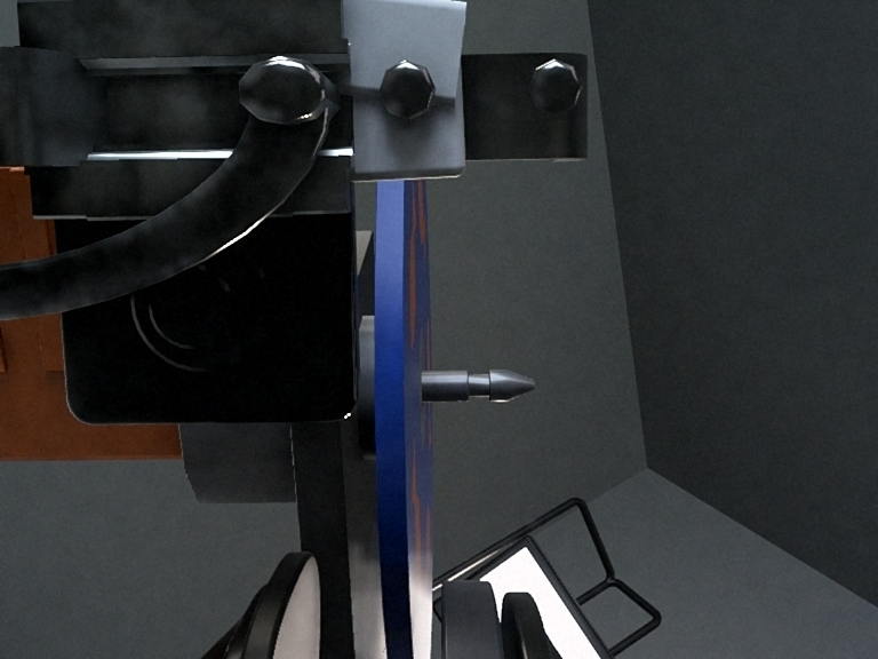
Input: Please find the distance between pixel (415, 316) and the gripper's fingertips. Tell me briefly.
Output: Around 4.6cm, I'd say.
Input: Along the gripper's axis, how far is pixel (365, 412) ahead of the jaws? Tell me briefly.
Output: About 4.1cm.
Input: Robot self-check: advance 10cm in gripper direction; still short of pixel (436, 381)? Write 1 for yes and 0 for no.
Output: 0
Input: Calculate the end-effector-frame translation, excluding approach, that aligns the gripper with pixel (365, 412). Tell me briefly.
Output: 0.6cm left and 0.4cm up in the gripper's frame.
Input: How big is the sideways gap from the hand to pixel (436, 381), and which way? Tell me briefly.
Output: From here, 0.7cm right.
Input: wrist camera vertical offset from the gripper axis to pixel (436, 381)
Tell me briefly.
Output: Estimate: 0.4cm up.
